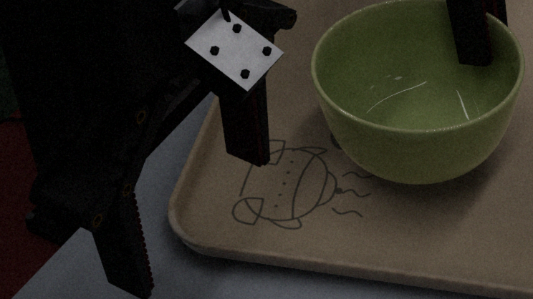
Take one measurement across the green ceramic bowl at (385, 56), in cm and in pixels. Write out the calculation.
Physical size ≈ 12.1 cm
Edges: (311, 56), (510, 119)
Apparent size = sqrt((510 - 311)^2 + (119 - 56)^2) = 209 px
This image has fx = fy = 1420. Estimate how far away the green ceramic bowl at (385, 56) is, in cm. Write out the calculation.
Depth = focal length * physical size / apparent size = 1420 * 12.1 / 209 = 82.2 cm
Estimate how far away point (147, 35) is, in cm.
56.8
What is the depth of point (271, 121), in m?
0.884
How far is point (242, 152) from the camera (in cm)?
71.6
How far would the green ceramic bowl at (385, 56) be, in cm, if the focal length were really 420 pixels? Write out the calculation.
Depth = focal length * physical size / apparent size = 420 * 12.1 / 209 = 24.3 cm
